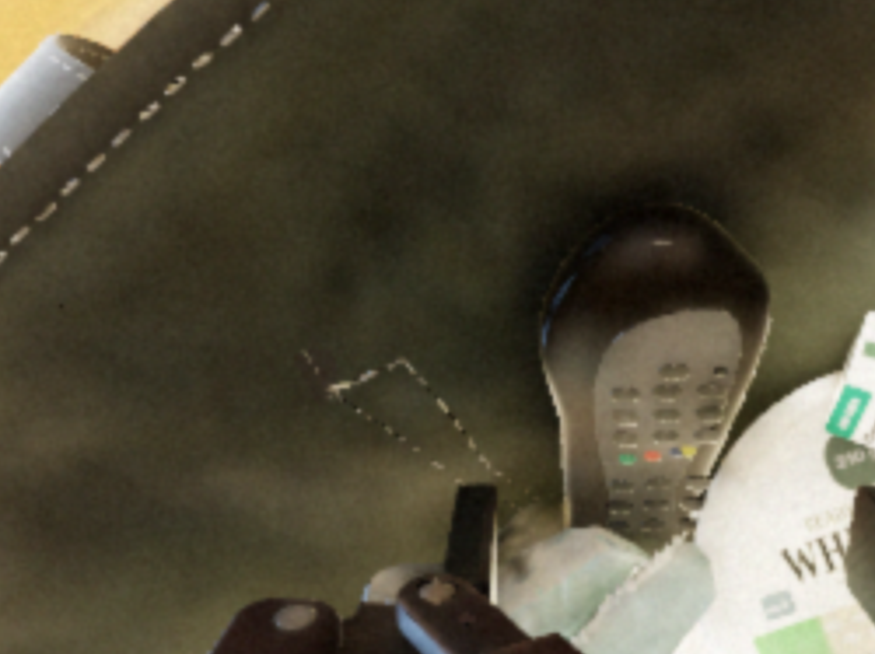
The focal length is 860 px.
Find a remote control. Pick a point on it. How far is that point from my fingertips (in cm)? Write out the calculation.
Where the fingertips would meet: pixel (668, 516), depth: about 17.4 cm
Remote control: pixel (617, 354), depth: about 23.0 cm
Ahead = object depth - fingertip depth = 23.0 - 17.4 = 5.6 cm
Right of the fingertips: about -0.6 cm
Down from the fingertips: about -3.7 cm
Straight-line distance = sqrt(ahead^2 + right^2 + down^2) = sqrt(5.6^2 + (-0.6)^2 + (-3.7)^2) = 6.7 cm
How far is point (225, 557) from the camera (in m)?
0.232
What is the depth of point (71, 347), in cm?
14.4
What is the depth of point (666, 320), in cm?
21.8
